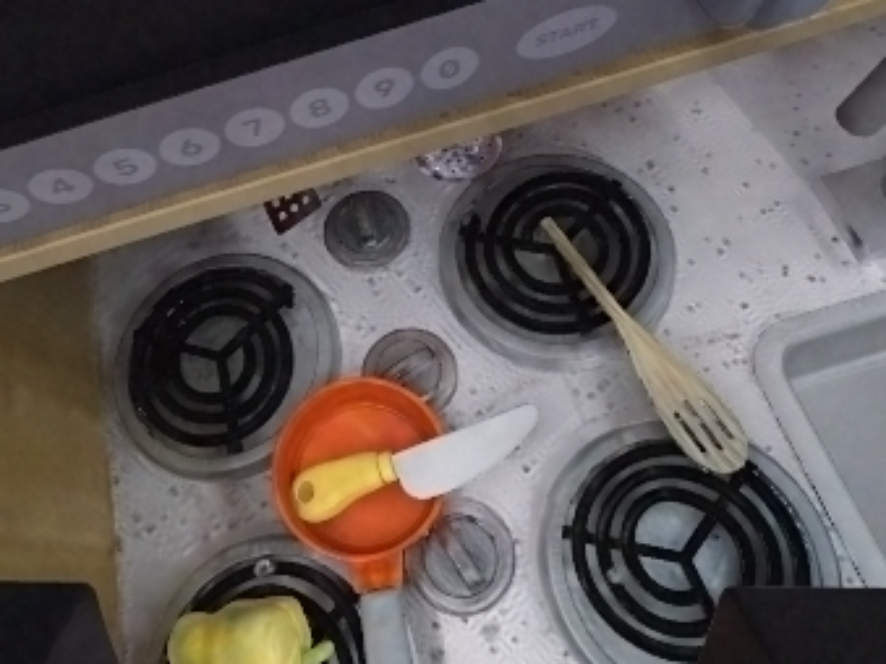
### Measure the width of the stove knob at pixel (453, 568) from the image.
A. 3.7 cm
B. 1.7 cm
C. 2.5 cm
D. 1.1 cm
A. 3.7 cm

